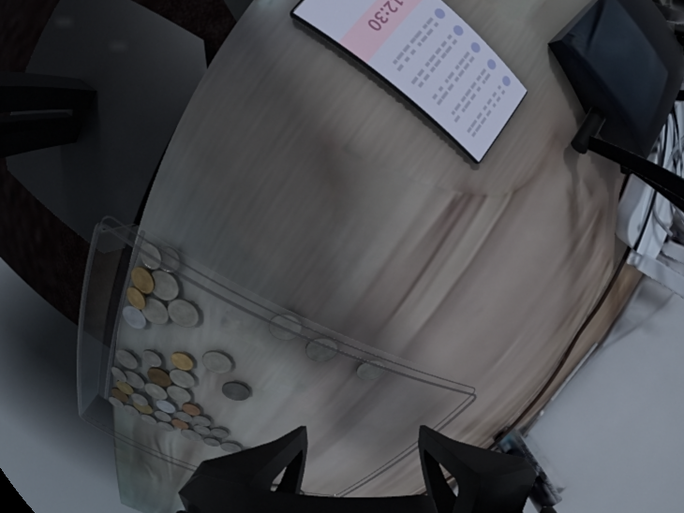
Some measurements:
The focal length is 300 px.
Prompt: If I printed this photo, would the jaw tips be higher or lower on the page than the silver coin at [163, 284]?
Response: The jaw tips are lower in the photo.

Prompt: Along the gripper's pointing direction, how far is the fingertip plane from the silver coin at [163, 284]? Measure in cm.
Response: Looks like 4.0 cm.

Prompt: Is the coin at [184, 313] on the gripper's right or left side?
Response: Left, no doubt.

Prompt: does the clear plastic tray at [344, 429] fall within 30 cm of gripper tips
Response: yep

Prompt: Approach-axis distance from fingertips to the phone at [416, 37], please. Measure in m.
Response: It's 0.011 m.

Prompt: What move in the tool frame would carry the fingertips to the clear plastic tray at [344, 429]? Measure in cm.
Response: You'd move 1.8 cm to the left, 9.3 cm down and 13.6 cm forward.

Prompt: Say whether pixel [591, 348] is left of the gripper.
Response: nope

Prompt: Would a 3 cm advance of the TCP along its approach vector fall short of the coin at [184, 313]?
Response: yep

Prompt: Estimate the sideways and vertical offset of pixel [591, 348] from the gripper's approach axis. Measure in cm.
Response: Aligning the claw with pixel [591, 348] in the gripper's frame takes 34.7 cm to the right and 6.2 cm down.

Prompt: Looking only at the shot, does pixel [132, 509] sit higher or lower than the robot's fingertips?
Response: In the shot, pixel [132, 509] appears lower than the robot's fingertips.

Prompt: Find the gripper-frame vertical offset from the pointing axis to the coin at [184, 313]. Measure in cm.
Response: In the end effector's frame, the vertical correction needed to align with the coin at [184, 313] is 5.1 cm up.

